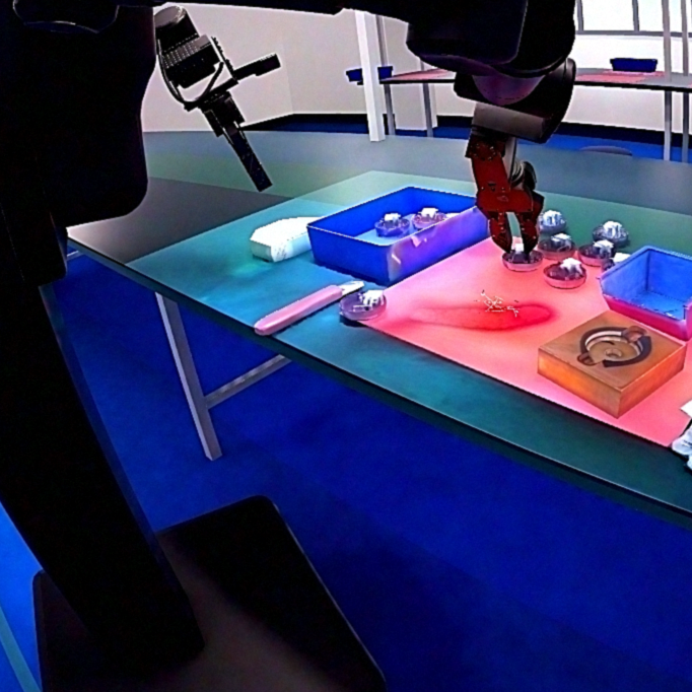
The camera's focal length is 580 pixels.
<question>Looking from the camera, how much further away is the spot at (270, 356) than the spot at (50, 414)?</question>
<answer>169.4 centimeters</answer>
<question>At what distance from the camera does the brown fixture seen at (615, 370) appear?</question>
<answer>52.8 centimeters</answer>
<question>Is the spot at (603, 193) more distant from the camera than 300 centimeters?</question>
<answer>No</answer>
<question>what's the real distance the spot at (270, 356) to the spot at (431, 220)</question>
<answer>139.7 centimeters</answer>
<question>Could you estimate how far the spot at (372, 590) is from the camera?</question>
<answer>130.1 centimeters</answer>
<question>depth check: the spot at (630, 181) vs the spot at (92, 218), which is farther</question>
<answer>The spot at (630, 181)</answer>
